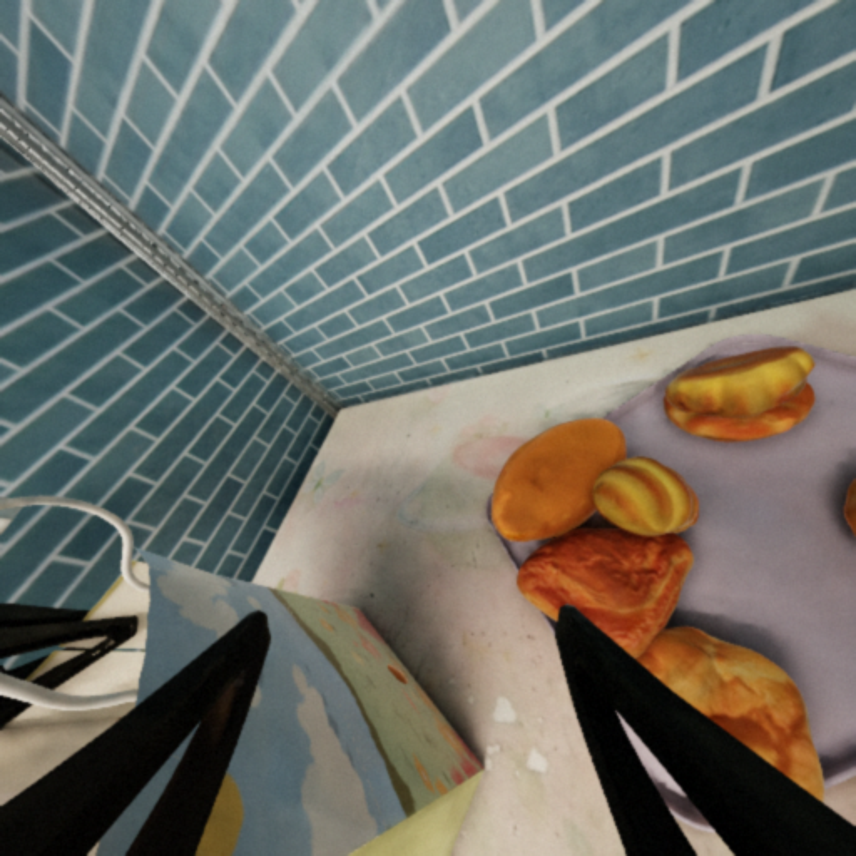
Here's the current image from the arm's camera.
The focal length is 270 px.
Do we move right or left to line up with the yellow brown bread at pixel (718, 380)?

right

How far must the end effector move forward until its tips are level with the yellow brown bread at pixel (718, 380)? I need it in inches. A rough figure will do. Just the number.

7

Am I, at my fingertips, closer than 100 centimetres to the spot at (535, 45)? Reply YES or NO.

YES

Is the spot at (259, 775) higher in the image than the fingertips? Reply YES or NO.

NO

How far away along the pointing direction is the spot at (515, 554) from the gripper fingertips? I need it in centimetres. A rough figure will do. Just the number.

18

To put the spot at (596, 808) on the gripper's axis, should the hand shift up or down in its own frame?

down

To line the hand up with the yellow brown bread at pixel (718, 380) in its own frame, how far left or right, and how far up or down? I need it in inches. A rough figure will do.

11 to the right / 2 up

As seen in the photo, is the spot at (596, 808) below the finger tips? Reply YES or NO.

YES

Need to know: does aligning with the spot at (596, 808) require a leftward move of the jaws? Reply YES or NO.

NO

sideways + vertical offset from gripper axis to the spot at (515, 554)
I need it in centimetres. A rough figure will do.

11 to the right / 15 down

